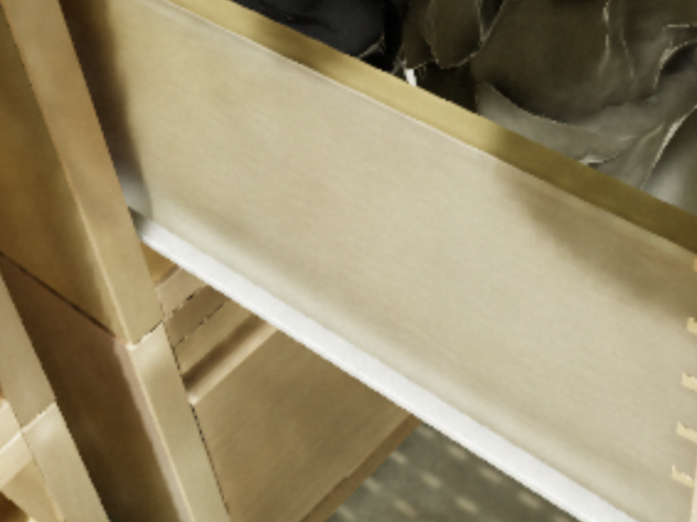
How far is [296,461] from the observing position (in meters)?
0.754

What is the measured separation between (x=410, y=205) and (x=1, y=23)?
162 mm

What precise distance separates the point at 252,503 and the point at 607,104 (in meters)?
0.321

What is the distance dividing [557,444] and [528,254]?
0.291 ft

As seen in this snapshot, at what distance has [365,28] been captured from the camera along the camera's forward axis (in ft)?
1.688

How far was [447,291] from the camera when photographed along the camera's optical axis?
0.445 metres

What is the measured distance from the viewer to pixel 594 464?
45.0cm

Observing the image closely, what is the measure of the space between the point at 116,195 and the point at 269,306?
3.04 inches

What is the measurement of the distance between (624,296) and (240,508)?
1.295 feet

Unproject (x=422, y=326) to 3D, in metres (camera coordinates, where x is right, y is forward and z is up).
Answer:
(0.025, 0.471, -0.023)

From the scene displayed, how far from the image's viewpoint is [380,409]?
80.1 cm

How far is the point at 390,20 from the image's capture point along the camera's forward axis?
539 millimetres

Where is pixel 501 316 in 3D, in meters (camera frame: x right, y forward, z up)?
(0.048, 0.431, -0.017)

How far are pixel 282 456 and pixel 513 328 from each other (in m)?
0.332

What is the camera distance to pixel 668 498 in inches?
17.03

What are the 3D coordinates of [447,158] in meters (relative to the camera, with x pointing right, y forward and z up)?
(0.028, 0.396, 0.029)

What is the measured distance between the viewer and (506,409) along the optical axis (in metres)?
0.468

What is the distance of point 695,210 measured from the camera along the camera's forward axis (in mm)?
543
